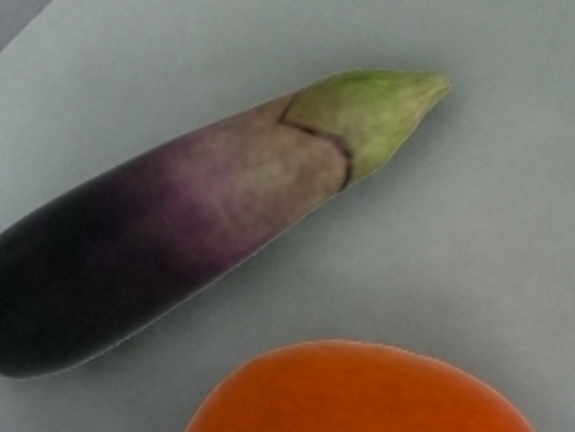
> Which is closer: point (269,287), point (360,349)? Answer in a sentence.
Depth-wise, of point (269,287) and point (360,349), the nearer is point (360,349).
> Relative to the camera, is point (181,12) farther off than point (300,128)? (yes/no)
Yes
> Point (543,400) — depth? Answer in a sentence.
Point (543,400) lies at roughly 5.1 in from the camera.
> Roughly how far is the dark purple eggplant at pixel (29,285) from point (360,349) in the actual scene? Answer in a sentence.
A string stretched from the dark purple eggplant at pixel (29,285) to point (360,349) would measure 3.7 in.
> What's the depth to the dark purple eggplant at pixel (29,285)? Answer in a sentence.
The depth of the dark purple eggplant at pixel (29,285) is 5.6 in.
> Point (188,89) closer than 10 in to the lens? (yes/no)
Yes
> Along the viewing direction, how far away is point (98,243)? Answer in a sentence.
Point (98,243) has a depth from the camera of 5.5 in.
